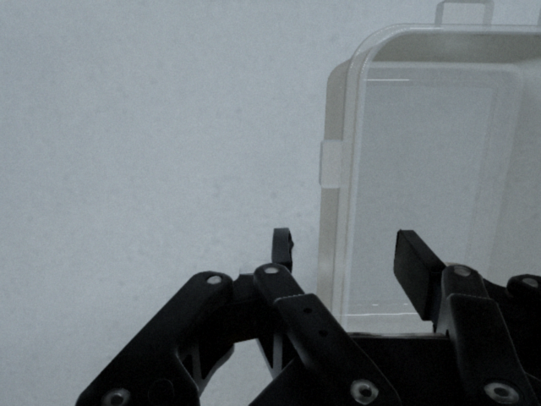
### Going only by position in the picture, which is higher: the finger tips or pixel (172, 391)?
the finger tips

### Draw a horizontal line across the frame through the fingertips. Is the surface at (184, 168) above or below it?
above

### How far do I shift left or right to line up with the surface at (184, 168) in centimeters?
8.3 to the left

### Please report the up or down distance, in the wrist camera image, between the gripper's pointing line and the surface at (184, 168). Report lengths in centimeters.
2.2 up

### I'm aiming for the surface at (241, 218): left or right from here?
left

